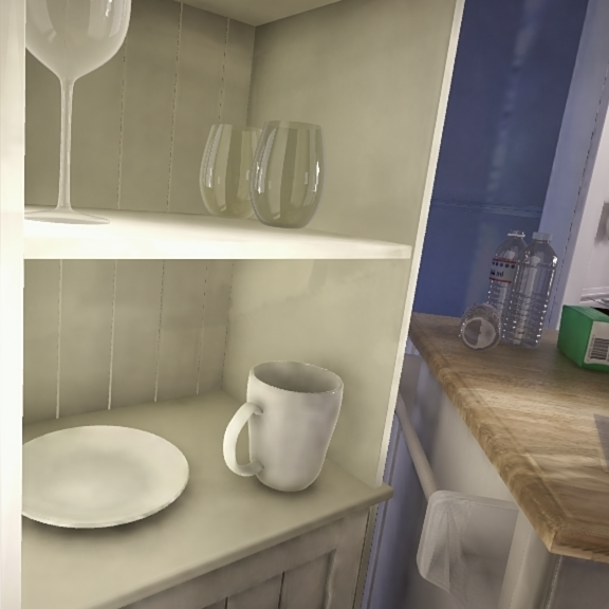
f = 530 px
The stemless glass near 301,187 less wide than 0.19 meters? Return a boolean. true
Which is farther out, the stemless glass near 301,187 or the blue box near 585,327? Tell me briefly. The blue box, by depth.
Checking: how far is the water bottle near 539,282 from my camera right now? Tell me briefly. Around 0.879 meters.
